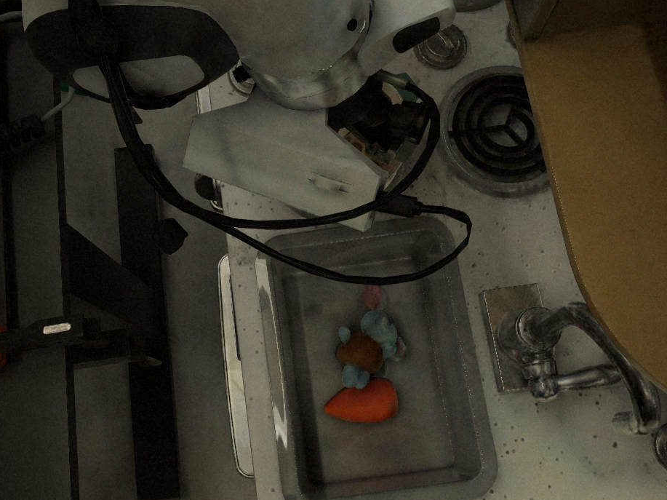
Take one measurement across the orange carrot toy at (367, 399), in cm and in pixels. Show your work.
Physical size ≈ 6.5 cm
Endpoints: (330, 399), (397, 399)
Size in pixels = 397 - 330 = 67 px
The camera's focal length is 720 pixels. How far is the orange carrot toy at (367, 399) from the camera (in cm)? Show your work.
Depth = focal length * physical size / size in pixels = 720 * 6.5 / 67 = 69.9 cm
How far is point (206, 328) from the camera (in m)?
1.233
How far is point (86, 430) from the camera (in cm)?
119.7
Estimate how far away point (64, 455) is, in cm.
50.2
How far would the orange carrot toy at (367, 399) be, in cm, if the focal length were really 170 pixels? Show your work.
Depth = focal length * physical size / size in pixels = 170 * 6.5 / 67 = 16.5 cm
